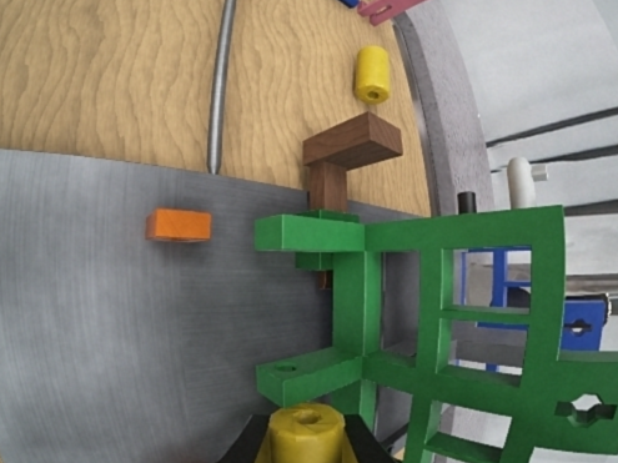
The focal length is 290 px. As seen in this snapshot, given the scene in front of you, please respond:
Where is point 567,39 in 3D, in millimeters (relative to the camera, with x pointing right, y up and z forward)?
(376, 282, 230)

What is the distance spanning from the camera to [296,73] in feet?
0.463

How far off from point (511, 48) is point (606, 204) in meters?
0.269

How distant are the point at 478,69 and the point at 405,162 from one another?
0.324 metres

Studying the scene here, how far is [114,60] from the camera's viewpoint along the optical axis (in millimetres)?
81

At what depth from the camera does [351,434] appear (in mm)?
64

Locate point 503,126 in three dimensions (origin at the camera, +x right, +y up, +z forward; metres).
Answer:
(0.291, 0.158, 0.344)

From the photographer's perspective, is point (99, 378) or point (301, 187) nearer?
point (99, 378)

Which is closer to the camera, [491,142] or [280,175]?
[280,175]

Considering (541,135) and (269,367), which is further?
(541,135)

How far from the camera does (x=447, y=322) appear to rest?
0.267 feet

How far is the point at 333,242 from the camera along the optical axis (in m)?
0.093

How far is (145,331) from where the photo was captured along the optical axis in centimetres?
8.1

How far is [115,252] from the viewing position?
0.252 feet

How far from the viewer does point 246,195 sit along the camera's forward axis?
0.360 ft

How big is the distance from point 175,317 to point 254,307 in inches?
1.24

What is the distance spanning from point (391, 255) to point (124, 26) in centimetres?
14.8
